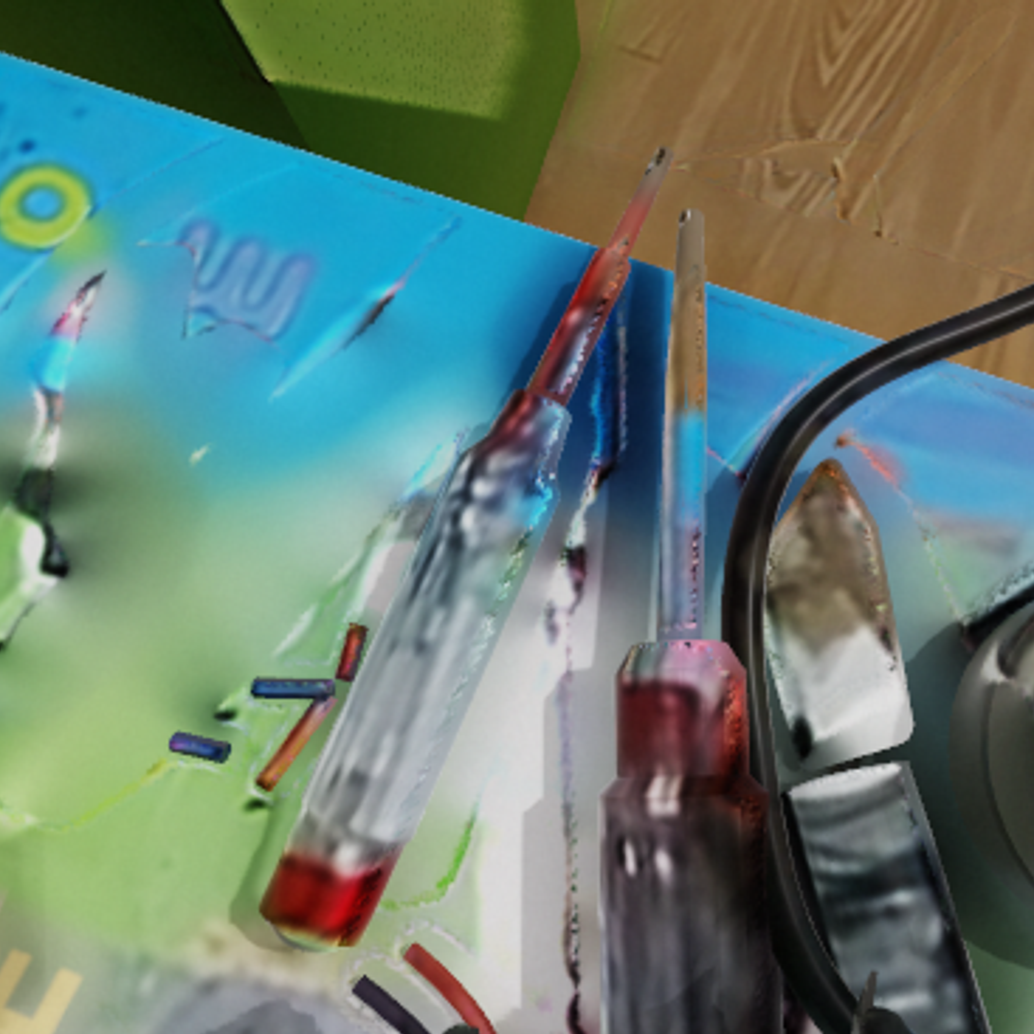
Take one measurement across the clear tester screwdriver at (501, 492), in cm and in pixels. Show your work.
Physical size ≈ 12.8 cm
Edge pixels: (298, 949), (645, 169)
Apparent size = √((645 - 298)² + (949 - 169)²) = 854 px
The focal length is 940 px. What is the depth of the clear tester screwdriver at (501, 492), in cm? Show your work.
Distance = focal length · physical size / apparent size = 940 · 12.8 / 854 = 14.1 cm
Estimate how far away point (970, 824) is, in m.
0.14
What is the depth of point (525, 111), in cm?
44.2
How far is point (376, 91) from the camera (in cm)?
29.5
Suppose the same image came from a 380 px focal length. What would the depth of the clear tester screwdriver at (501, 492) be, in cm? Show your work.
Distance = focal length · physical size / apparent size = 380 · 12.8 / 854 = 5.7 cm
